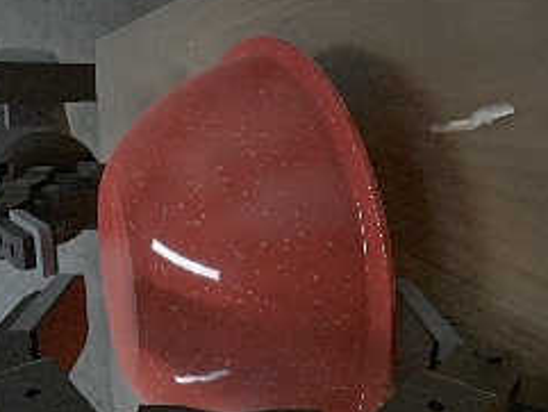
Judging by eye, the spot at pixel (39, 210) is 258 millimetres from the camera.
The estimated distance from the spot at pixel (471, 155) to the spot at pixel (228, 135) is 64 millimetres.
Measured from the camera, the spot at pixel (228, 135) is 145 millimetres away.
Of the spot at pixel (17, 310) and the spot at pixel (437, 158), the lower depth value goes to the spot at pixel (17, 310).
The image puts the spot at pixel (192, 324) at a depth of 137 millimetres.
